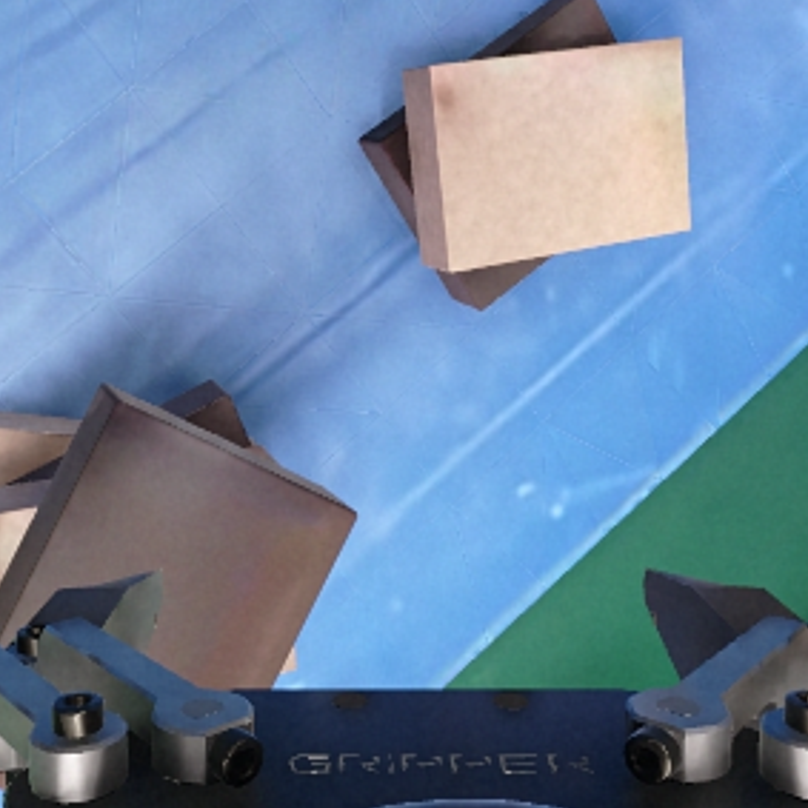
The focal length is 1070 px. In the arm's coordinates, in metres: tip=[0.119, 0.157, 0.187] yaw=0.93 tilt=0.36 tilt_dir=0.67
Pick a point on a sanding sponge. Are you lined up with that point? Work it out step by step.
Sanding sponge: at (572, 112)
Spot straight below the gripper: (219, 391)
Offset right in the picture ≈ 0.111 m
Offset up in the picture ≈ 0.097 m
Picture right, in the arm's axes = (cos(yaw), sin(yaw)) = (cos(0.93), sin(0.93)) = (0.598, 0.802)
Picture up, in the arm's axes = (-sin(yaw), cos(yaw)) = (-0.802, 0.598)
Move = offset right × picture right + offset up × picture up = 0.111 × (0.598, 0.802) + 0.097 × (-0.802, 0.598) = (-0.011, 0.147) m
New position = tip + move = (0.119, 0.157) + (-0.011, 0.147) = (0.108, 0.304) m
Length of the move = √((-0.011)² + 0.147²) = 0.147 m
Lined up (within 0.02 m)? 0.147 ≥ 0.02, so no
